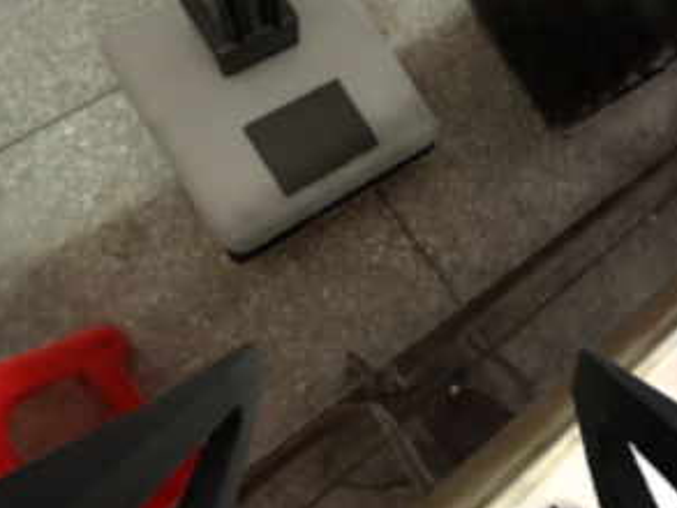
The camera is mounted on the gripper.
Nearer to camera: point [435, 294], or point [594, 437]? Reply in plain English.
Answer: It looks like point [594, 437] is nearer.
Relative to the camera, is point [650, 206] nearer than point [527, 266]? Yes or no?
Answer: no
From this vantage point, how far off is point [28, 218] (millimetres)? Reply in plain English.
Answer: Looks like 1012 mm.
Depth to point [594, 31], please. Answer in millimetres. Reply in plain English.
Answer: Depth: 791 mm.
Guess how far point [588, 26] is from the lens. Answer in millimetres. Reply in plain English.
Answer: 800 mm.
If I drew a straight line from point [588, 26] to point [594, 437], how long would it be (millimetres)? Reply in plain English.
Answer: Roughly 952 mm in a straight line.
